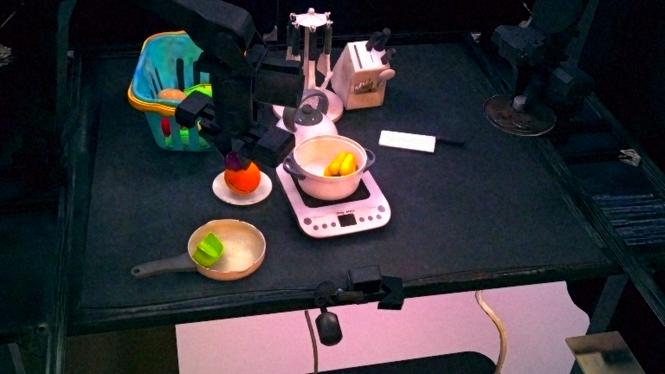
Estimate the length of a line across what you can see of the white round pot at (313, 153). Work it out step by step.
Actual size ~ 12.3 cm
Opposite edges: (298, 143), (358, 186)
Size in the image = sqrt((358 - 298)**2 + (186 - 143)**2) = 74 px
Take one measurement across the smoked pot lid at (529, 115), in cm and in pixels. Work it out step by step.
Actual size ~ 11.9 cm
Opposite edges: (483, 110), (556, 119)
Size in the image = sqrt((556 - 483)**2 + (119 - 110)**2) = 74 px
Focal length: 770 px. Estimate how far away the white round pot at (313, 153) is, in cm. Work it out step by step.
Distance = focal length * actual size / size in the image = 770 * 12.3 / 74 = 128.0 cm
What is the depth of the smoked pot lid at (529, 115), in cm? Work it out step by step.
Distance = focal length * actual size / size in the image = 770 * 11.9 / 74 = 123.8 cm
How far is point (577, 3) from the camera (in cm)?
108.8
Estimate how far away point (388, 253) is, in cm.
122.1
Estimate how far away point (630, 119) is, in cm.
160.9
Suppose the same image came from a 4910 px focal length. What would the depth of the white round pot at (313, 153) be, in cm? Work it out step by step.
Distance = focal length * actual size / size in the image = 4910 * 12.3 / 74 = 816.1 cm
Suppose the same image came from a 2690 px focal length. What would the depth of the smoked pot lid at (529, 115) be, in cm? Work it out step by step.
Distance = focal length * actual size / size in the image = 2690 * 11.9 / 74 = 432.6 cm
